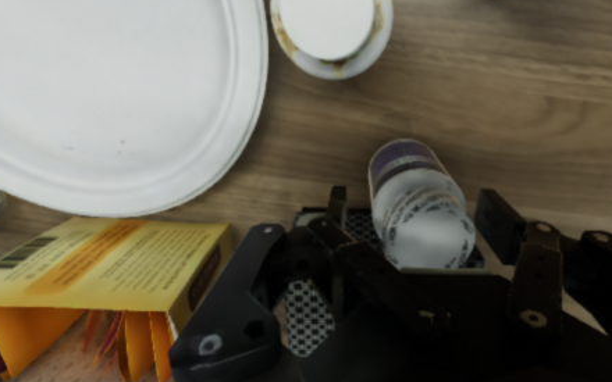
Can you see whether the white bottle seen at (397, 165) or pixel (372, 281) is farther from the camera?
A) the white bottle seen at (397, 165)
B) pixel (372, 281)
A
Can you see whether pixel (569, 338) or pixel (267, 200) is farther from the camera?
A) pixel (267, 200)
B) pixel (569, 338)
A
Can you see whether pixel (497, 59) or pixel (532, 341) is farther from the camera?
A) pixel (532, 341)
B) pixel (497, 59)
B
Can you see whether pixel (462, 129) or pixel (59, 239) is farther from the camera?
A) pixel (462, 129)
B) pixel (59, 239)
B
